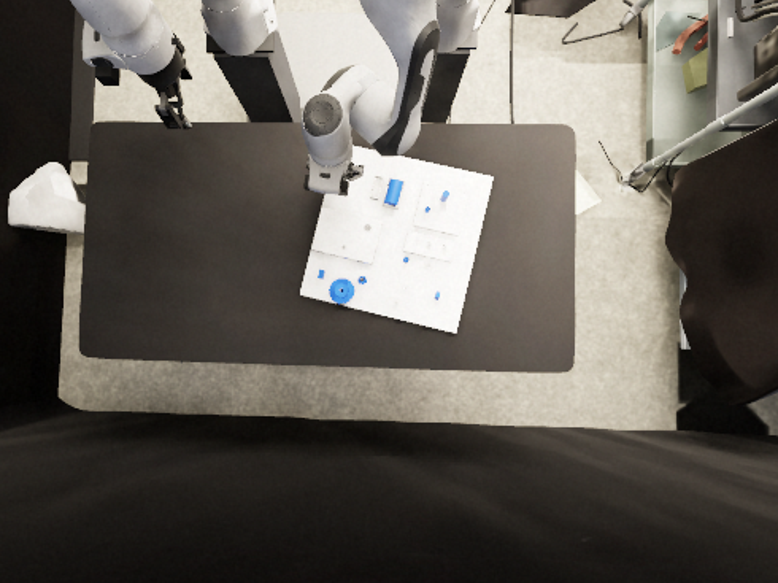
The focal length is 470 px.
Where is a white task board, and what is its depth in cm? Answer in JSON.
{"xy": [435, 235], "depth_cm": 113.0}
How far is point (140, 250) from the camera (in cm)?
117.6
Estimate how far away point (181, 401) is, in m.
1.962
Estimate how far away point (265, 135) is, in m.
1.173
